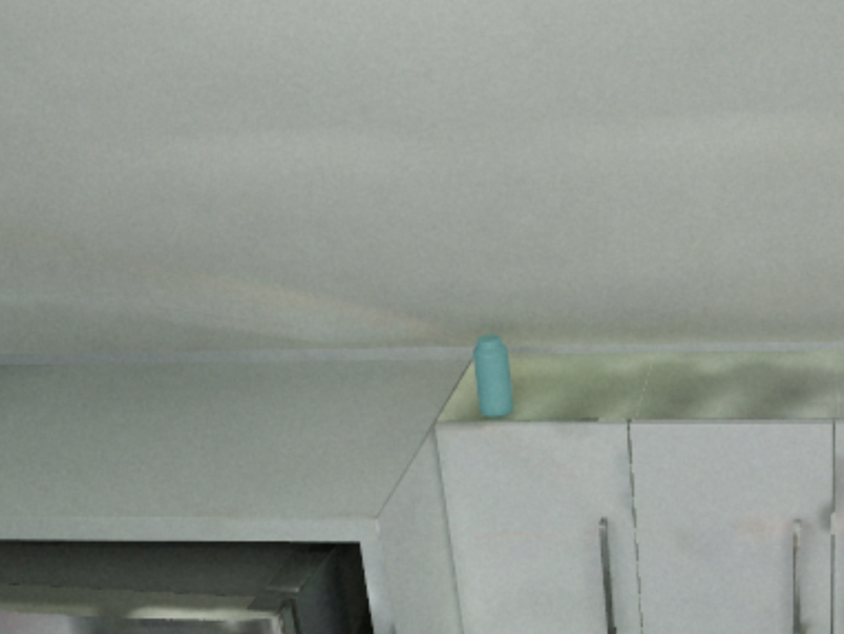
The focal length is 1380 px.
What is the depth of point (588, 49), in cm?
124.2
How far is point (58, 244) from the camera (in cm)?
193.7
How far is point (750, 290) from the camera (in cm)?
216.0
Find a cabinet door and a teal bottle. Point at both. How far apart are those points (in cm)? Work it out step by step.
Cabinet door: pixel (575, 480), depth ~ 238.5 cm
Teal bottle: pixel (496, 350), depth ~ 233.4 cm
Difference across the image ~ 25.7 cm
Depth difference = 238.5 - 233.4 = 5.1 cm
Distance = sqrt(difference across the image**2 + depth difference**2) = sqrt(25.7**2 + 5.1**2) = 26.2 cm
